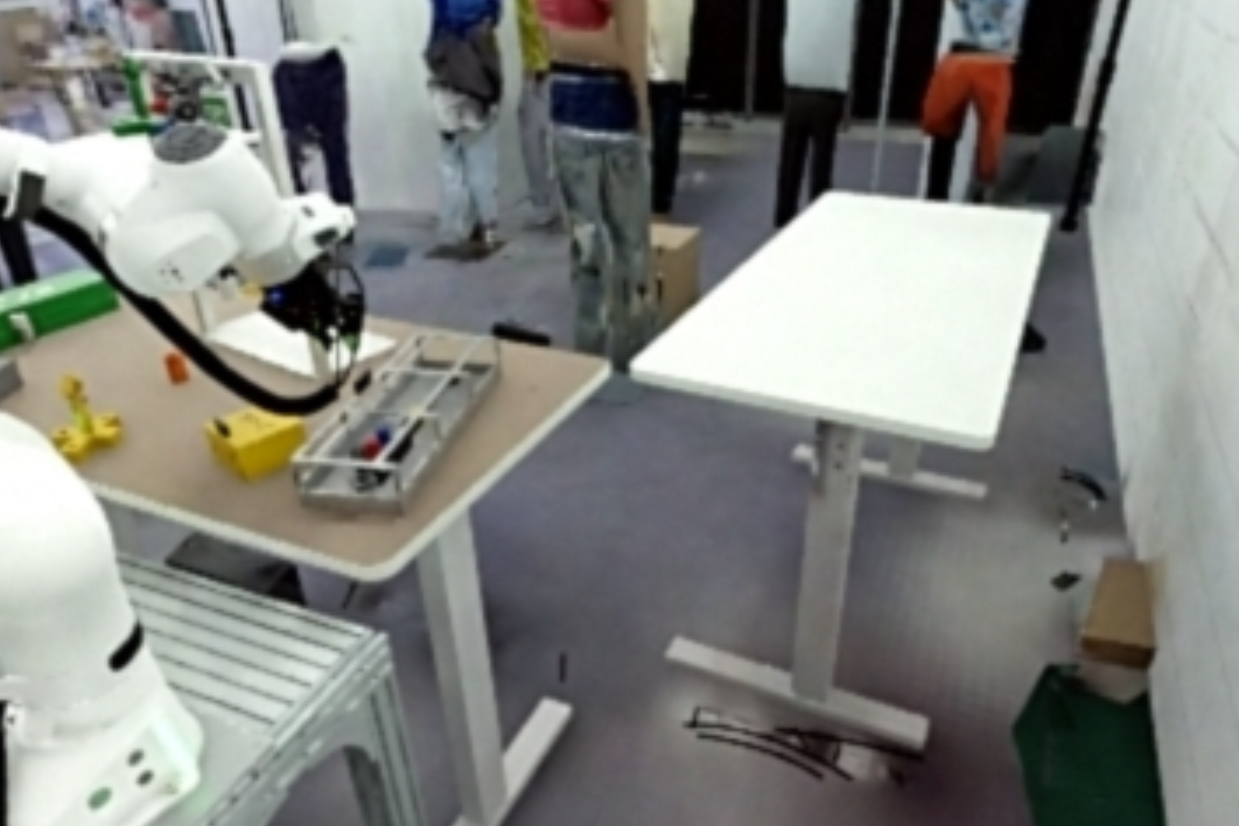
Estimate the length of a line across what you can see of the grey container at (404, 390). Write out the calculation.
Physical size ≈ 16.5 cm
Edge pixels: (354, 390), (447, 456)
Size in pixels = sqrt((447 - 354)^2 + (456 - 390)^2) = 114 px
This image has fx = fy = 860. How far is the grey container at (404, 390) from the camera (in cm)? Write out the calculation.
Distance from the camera = focal length * physical size / size in pixels = 860 * 16.5 / 114 = 124.5 cm
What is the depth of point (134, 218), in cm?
83.0
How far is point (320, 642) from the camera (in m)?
1.07
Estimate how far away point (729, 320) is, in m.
1.71
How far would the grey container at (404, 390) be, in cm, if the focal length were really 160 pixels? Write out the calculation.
Distance from the camera = focal length * physical size / size in pixels = 160 * 16.5 / 114 = 23.2 cm
